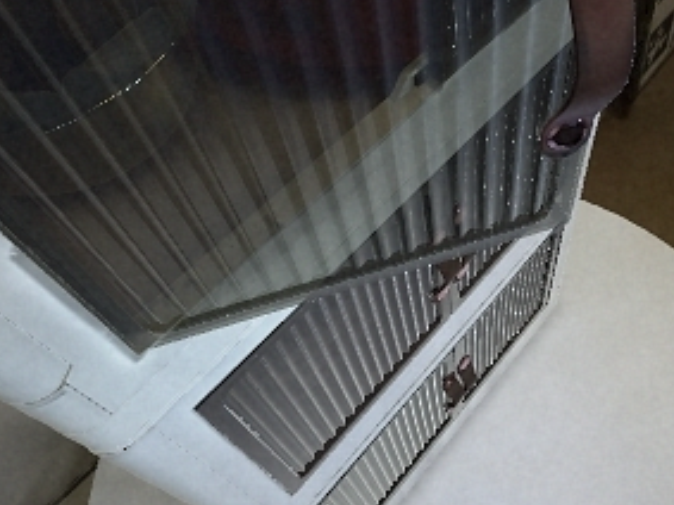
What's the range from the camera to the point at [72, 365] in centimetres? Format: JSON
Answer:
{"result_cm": 25.3}
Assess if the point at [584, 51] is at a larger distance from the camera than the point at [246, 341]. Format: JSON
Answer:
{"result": false}
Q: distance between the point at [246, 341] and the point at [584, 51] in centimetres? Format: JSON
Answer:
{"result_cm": 21.7}
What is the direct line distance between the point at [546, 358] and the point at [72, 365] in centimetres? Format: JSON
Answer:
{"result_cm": 70.4}
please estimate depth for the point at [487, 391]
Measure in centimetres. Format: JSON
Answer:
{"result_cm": 82.1}
